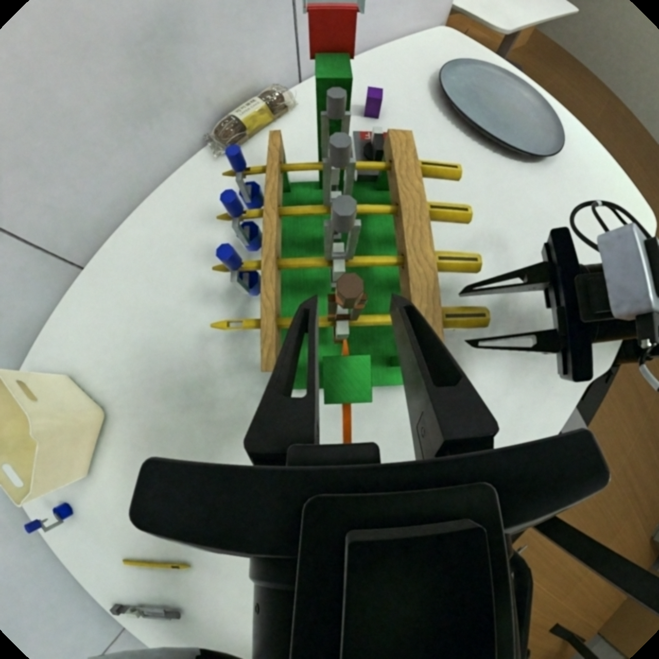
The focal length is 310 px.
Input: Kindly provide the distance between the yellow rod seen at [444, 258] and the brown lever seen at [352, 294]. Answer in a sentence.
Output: The distance separating the yellow rod seen at [444, 258] and the brown lever seen at [352, 294] is roughly 11.6 centimetres.
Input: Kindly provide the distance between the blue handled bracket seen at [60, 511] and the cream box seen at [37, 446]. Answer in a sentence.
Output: The distance separating the blue handled bracket seen at [60, 511] and the cream box seen at [37, 446] is roughly 17.6 centimetres.
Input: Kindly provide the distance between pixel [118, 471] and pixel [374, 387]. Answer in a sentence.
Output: The distance separating pixel [118, 471] and pixel [374, 387] is roughly 31.6 centimetres.
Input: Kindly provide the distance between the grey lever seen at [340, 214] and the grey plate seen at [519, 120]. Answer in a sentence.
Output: The distance separating the grey lever seen at [340, 214] and the grey plate seen at [519, 120] is roughly 44.7 centimetres.
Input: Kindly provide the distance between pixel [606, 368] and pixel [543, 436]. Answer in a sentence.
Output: The distance separating pixel [606, 368] and pixel [543, 436] is roughly 14.6 centimetres.
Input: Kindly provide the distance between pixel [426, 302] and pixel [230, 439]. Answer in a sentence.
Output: The distance separating pixel [426, 302] and pixel [230, 439] is roughly 22.6 centimetres.
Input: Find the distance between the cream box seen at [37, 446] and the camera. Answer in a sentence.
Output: The cream box seen at [37, 446] appears at a camera distance of 17.5 centimetres.
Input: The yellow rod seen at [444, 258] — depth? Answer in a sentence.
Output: The scene depth at the yellow rod seen at [444, 258] is 21.4 centimetres.
